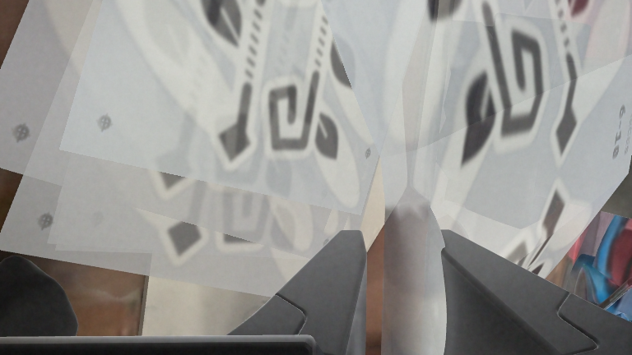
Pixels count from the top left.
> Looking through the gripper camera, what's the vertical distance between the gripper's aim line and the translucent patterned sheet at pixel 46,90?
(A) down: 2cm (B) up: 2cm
B
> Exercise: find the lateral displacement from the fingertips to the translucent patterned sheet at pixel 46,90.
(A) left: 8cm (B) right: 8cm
A
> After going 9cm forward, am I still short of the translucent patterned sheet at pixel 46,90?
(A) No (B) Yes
A
